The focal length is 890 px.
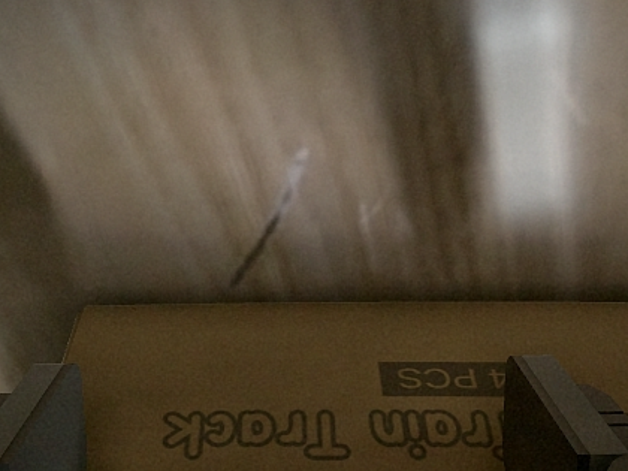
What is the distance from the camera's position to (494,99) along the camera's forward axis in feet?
0.528

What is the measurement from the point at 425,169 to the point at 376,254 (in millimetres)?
23

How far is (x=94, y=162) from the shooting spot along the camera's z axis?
0.167m

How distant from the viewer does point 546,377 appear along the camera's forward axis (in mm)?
137

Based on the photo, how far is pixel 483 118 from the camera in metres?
0.163

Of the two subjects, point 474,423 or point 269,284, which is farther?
point 269,284

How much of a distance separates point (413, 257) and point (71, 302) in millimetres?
73

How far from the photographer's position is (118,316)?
0.603 feet

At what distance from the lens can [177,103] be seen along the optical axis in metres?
0.160

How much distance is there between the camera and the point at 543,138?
0.166m

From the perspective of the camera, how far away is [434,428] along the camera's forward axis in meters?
0.161

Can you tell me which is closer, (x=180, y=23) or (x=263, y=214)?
(x=180, y=23)

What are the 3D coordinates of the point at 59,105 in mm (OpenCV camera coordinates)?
(-46, -24, 159)

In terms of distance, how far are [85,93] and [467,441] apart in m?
0.092

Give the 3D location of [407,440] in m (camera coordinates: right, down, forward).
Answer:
(0.017, 0.036, 0.158)

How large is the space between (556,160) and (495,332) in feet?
0.121

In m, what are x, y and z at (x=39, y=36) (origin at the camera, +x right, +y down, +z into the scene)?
(-0.047, -0.034, 0.151)

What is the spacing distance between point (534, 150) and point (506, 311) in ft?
0.121

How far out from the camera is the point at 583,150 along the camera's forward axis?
0.168 metres

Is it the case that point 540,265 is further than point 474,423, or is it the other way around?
point 540,265
